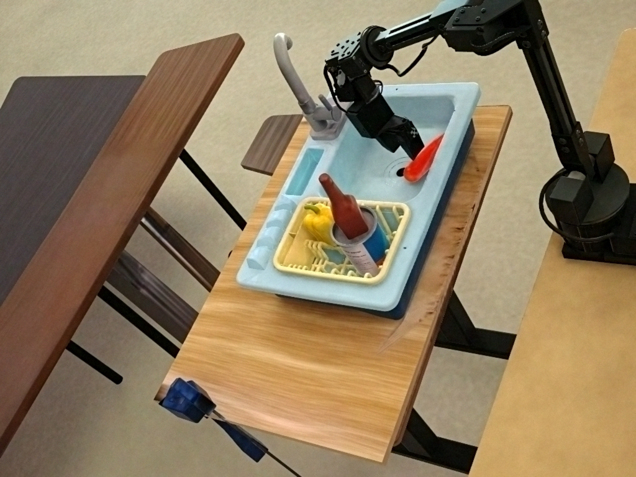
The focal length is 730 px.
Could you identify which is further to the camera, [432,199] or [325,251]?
[325,251]

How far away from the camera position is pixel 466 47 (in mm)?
731

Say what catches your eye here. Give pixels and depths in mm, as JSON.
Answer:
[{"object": "gray faucet spout", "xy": [295, 83], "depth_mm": 1084}, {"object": "blue clamp", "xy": [184, 393], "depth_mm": 986}, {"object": "yellow dish rack", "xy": [298, 243], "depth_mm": 1039}, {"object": "brown bottle", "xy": [349, 215], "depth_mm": 918}]

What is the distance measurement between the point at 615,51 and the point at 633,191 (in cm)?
33.8

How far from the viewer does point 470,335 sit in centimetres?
164.1

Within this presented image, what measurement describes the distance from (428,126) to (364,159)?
0.113 metres

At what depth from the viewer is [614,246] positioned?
35.46 inches

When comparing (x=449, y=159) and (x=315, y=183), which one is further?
(x=315, y=183)

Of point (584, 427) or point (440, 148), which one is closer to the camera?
point (584, 427)

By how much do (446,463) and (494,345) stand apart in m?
0.285

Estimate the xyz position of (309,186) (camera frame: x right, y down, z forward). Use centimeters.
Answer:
(-1.3, -7.9, 110.0)

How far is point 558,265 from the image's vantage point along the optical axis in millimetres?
968

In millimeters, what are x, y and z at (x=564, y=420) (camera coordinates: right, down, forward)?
(286, 211, 845)

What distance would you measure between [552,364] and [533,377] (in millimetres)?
28

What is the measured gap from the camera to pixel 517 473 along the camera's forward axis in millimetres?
833

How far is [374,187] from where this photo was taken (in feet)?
3.687

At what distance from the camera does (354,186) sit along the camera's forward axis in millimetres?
1144

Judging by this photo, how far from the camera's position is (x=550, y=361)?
89.4cm
